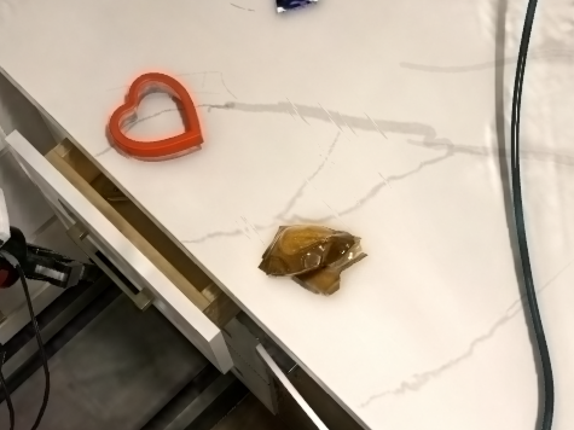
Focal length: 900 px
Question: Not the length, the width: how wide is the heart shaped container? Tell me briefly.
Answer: Approximately 0.096m.

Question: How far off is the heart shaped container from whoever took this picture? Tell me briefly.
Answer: Approximately 0.985m.

